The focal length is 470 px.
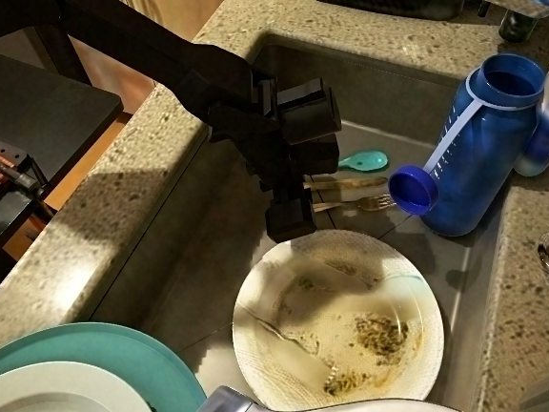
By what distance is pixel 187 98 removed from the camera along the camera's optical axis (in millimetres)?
474

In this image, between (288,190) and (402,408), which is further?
(288,190)

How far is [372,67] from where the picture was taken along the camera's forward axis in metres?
0.692

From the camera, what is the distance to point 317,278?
65.6 centimetres

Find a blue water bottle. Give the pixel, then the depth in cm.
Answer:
[482,149], 51.6 cm

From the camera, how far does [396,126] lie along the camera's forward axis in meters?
0.783

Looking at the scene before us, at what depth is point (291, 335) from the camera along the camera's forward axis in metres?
0.613

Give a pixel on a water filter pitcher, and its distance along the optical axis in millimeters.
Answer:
[233, 398], 195 millimeters

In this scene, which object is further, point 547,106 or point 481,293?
point 481,293

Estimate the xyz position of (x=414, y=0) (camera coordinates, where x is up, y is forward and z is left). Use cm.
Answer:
(30.6, 68.7, -20.9)

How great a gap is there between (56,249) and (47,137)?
0.825ft

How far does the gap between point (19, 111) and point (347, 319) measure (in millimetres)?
580

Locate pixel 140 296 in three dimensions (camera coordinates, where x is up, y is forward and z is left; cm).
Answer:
(-11.4, 60.0, 17.0)

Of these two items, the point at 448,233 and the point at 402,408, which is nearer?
the point at 402,408

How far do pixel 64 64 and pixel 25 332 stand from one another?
1347 millimetres

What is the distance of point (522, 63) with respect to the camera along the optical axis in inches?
19.62

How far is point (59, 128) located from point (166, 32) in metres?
0.335

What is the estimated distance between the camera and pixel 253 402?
7.40 inches

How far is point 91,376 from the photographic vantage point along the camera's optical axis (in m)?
0.414
